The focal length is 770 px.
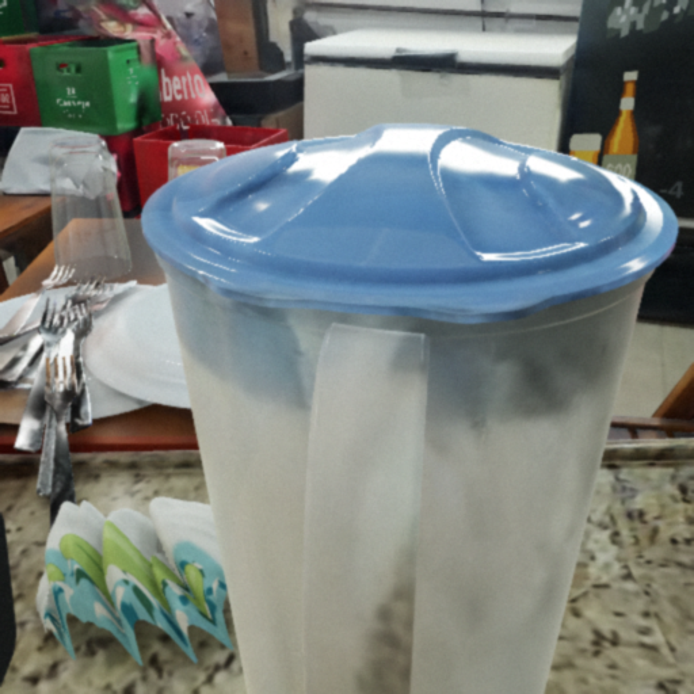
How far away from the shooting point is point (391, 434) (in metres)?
0.167

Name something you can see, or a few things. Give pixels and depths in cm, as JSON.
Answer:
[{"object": "metal cutlery", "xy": [79, 412], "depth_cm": 56.6}, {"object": "patterned cloth", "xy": [170, 560], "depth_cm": 41.8}]

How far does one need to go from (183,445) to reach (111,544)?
16.5cm

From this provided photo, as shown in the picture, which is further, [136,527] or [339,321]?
[136,527]

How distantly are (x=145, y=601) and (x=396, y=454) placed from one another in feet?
0.871

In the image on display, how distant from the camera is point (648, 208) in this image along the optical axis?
237 millimetres

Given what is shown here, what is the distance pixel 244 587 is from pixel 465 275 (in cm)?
14.8

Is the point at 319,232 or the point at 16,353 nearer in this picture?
the point at 319,232

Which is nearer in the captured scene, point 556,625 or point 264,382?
point 264,382

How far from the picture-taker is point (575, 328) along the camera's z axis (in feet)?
0.658

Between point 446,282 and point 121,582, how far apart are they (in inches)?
10.92

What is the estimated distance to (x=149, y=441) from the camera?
56.6 cm

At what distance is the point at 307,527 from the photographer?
0.555ft

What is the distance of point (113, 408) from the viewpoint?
59.1cm

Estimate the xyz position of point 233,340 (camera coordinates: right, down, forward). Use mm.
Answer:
(-31, -2, 210)

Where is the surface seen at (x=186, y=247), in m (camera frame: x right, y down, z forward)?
(-0.044, -0.027, 0.210)

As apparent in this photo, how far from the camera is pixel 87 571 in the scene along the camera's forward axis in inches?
15.49

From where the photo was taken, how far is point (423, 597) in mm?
235
